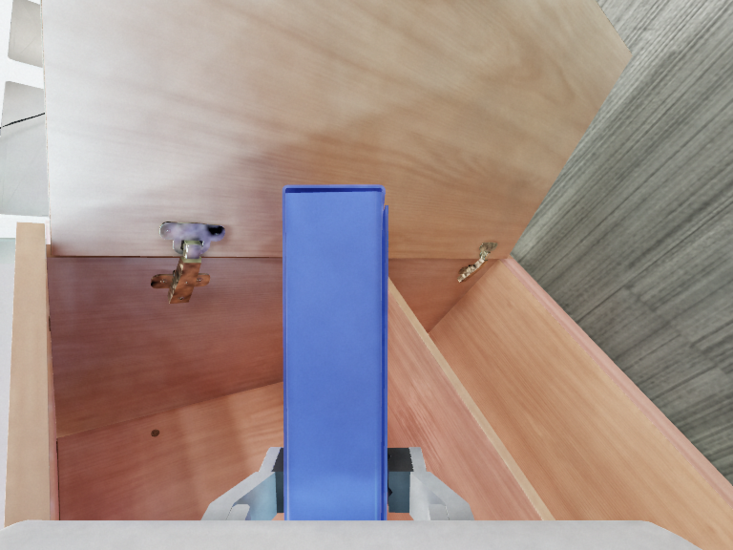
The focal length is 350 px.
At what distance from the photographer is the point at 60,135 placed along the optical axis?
0.27m

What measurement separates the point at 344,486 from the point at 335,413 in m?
0.03

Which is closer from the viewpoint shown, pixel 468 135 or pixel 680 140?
pixel 468 135

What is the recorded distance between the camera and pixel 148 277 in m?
0.39

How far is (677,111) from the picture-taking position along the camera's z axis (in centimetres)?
65.0

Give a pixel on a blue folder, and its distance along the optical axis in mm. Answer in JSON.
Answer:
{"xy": [326, 327], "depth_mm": 130}

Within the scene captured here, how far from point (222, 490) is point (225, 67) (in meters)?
0.61

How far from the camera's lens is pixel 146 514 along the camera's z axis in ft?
1.68

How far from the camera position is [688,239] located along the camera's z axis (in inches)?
25.32

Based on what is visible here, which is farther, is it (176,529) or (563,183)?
(563,183)

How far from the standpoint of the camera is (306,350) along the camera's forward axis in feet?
0.43

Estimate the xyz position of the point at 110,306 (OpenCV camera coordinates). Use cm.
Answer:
(-28.2, 3.4, 38.9)

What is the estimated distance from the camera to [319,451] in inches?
5.15

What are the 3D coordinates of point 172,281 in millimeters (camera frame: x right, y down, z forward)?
(-219, 7, 399)

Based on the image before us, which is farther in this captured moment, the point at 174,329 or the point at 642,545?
the point at 174,329

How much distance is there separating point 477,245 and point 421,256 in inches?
6.45

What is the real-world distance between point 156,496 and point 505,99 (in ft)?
2.59

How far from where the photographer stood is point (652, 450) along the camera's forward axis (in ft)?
2.08
